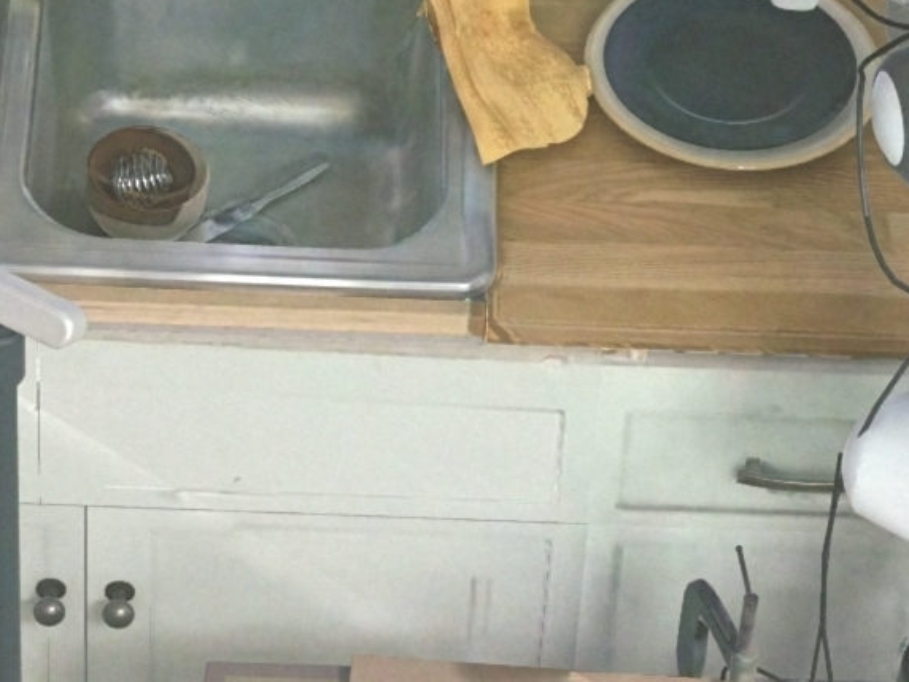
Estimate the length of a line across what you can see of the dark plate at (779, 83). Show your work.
Physical size ≈ 22.0 cm
Edge pixels: (608, 33), (848, 101)
Size in pixels = √((848 − 608)² + (101 − 33)²) = 249 px
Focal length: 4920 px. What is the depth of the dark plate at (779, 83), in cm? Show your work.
Depth = focal length × physical size ÷ size in pixels = 4920 × 22.0 ÷ 249 = 434.7 cm
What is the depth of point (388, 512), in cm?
420.9
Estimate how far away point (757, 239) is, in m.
4.16
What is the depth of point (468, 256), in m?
4.11
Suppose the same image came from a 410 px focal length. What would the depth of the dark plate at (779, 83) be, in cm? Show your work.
Depth = focal length × physical size ÷ size in pixels = 410 × 22.0 ÷ 249 = 36.2 cm
